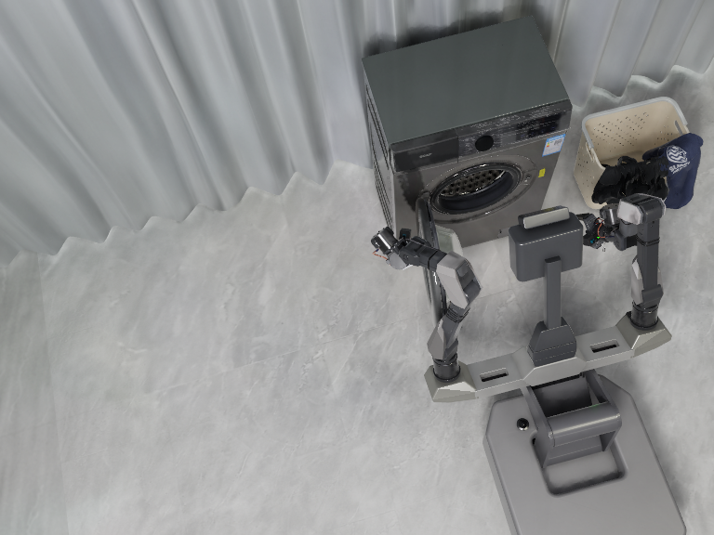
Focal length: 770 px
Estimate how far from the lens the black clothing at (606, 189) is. About 9.7 ft.
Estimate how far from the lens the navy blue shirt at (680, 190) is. About 10.1 ft.
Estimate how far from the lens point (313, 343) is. About 10.1 ft.
